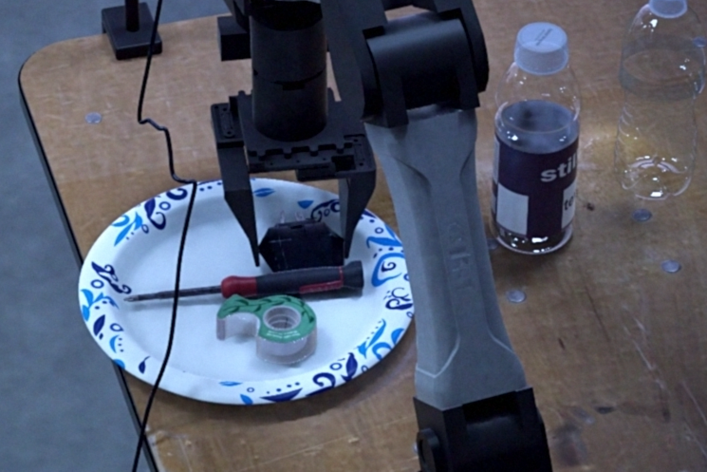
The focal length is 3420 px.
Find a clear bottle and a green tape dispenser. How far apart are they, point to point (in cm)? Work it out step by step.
Clear bottle: pixel (548, 106), depth ≈ 255.7 cm
Green tape dispenser: pixel (270, 316), depth ≈ 257.0 cm
Difference across the image ≈ 26.0 cm
Depth difference = 257.0 - 255.7 = 1.3 cm
Distance = sqrt(difference across the image^2 + depth difference^2) = sqrt(26.0^2 + 1.3^2) = 26.0 cm
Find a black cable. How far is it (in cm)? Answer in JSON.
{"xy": [168, 143], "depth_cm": 248.7}
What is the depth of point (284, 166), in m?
2.57
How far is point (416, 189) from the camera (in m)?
2.27
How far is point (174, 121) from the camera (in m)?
2.78
